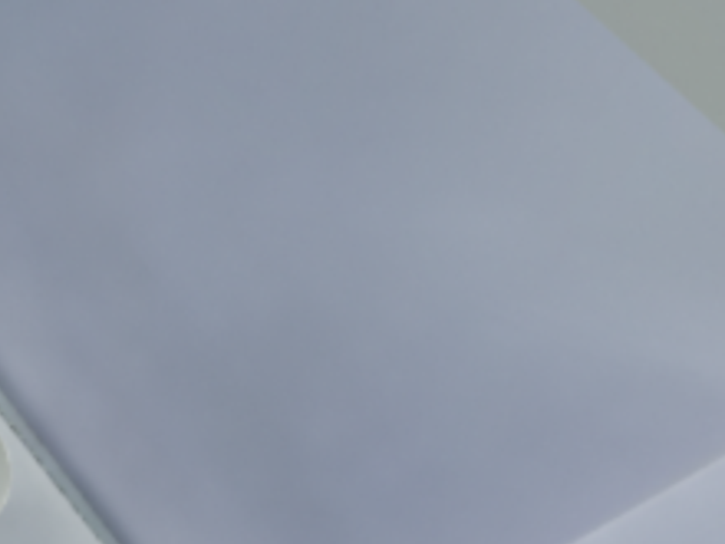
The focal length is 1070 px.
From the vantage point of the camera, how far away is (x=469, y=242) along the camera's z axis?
3.142 feet

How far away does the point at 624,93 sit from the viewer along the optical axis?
834 millimetres

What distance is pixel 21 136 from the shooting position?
4.153 feet

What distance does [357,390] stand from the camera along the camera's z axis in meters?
1.105

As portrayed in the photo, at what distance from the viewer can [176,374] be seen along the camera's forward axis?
127.1cm

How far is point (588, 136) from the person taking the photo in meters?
0.862

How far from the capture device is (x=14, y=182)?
51.71 inches

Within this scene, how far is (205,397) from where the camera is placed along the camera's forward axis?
125.5cm

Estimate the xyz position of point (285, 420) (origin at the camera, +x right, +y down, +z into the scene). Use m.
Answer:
(-0.086, 0.164, 1.188)

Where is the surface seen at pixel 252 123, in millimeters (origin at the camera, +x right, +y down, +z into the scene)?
(-108, -143, 1042)

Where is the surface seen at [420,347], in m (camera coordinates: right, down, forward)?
(0.050, 0.072, 1.036)

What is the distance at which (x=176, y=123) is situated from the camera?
110.1cm
